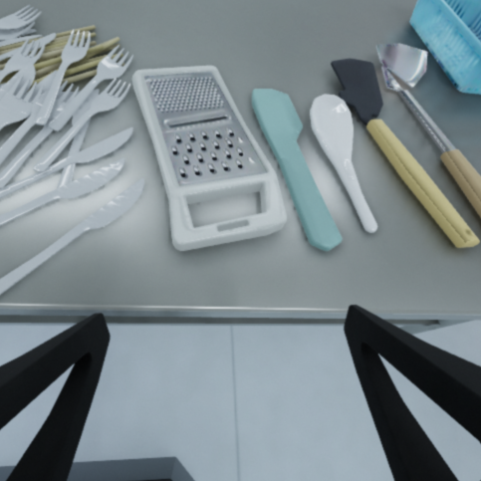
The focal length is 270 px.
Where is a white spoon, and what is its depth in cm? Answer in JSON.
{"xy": [330, 119], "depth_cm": 35.6}
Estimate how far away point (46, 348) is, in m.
0.08
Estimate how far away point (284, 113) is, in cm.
34.1
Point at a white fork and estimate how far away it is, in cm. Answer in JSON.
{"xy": [67, 56], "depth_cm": 31.9}
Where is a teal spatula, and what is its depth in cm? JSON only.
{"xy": [268, 108], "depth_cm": 34.1}
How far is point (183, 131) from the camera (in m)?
0.29
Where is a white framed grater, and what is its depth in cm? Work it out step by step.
Position in the image: (222, 146)
Edges: (158, 163), (254, 139)
Size in the image = sqrt((254 - 158)**2 + (163 - 139)**2) = 99 px
True size ~ 11.0 cm
Depth = focal length * true size / size in the image = 270 * 11.0 / 99 = 30.0 cm
